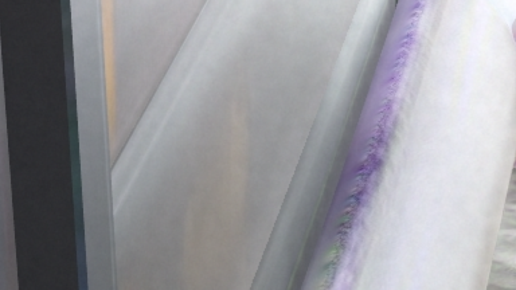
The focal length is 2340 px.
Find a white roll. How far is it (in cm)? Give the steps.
Position in the image: (448, 90)
Opposite edges: (361, 112), (513, 163)
Apparent size = √((513 - 361)² + (163 - 112)²) = 160 px
True size ≈ 8.9 cm
Depth = focal length · true size / apparent size = 2340 · 8.9 / 160 = 130.2 cm
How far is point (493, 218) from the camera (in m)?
1.23
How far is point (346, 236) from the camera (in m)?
1.13
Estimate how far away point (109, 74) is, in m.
0.72
